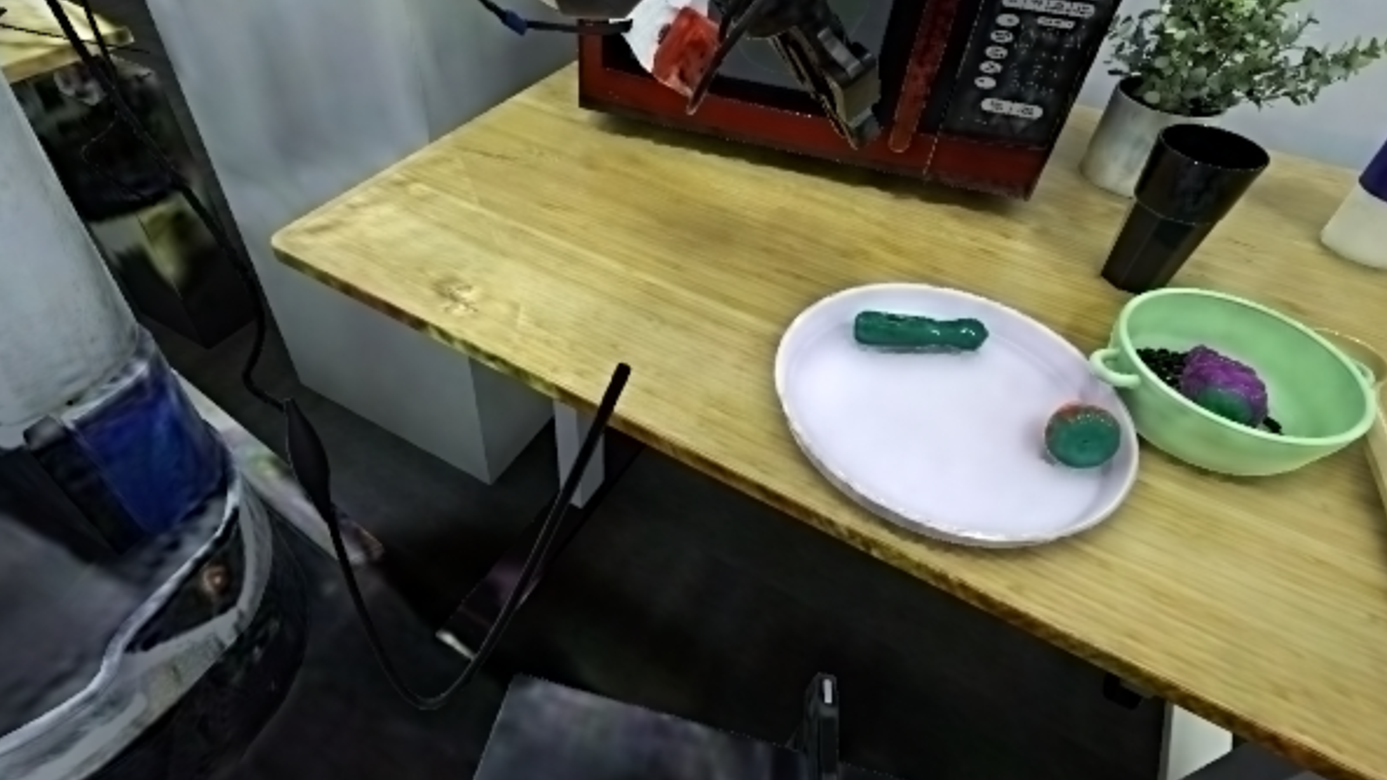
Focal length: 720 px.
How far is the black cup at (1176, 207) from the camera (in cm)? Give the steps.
Real size ≈ 7.1 cm
Edge pixels: (1138, 176), (1207, 233)
Size in the image = √((1207 − 1138)² + (233 − 176)²) = 89 px
Distance = focal length × real size / size in the image = 720 × 7.1 / 89 = 57.4 cm
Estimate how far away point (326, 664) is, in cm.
120.6
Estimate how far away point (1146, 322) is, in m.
0.570
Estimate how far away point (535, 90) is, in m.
0.911
